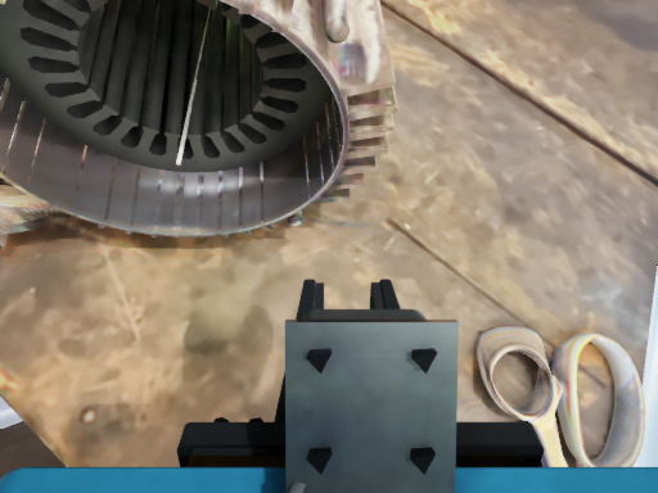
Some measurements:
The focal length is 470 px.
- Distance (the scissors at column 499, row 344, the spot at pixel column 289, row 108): 6.1 in.
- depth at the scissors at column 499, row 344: 9.4 in.
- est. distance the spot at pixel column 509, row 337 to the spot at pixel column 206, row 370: 6.1 in.
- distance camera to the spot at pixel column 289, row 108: 8.6 in.
